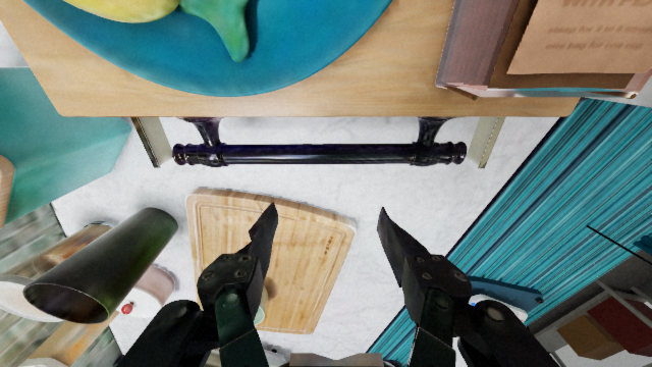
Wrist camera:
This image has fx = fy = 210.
What's the distance from my viewpoint to the dark cup at (106,268)?
274 millimeters.

Let's figure out how wide the dark cup at (106,268) is.
93 millimeters.

